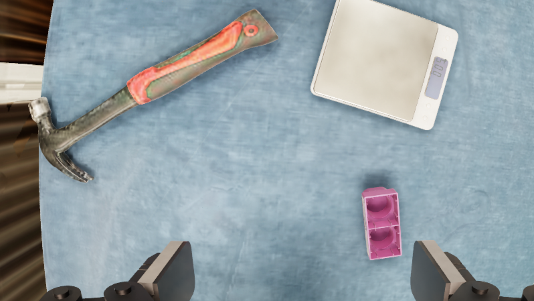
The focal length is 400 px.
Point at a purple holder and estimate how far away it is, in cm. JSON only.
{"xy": [375, 213], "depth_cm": 38.7}
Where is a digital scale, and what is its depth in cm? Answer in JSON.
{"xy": [367, 53], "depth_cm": 35.0}
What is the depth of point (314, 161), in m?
0.384
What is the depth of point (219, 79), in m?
0.371
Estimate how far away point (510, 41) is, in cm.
36.1
